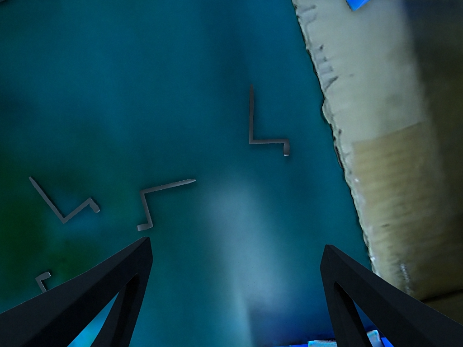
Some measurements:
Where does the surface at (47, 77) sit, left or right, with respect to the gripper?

left

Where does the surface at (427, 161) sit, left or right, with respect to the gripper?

right

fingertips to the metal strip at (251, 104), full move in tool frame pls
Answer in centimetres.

0.9 cm to the right; 4.4 cm up; 10.2 cm forward

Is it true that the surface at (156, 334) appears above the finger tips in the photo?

no

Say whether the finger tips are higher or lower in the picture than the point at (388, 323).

higher

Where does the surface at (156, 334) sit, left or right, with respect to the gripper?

left

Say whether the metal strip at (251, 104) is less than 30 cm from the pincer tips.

yes

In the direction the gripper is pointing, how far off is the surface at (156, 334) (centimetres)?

3.4 cm

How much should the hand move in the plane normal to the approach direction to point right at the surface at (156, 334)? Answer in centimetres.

6.2 cm to the left; 12.0 cm down

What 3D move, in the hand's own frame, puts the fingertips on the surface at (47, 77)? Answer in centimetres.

14.1 cm to the left; 6.0 cm up; 10.9 cm forward

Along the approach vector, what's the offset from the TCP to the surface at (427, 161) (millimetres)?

86 mm

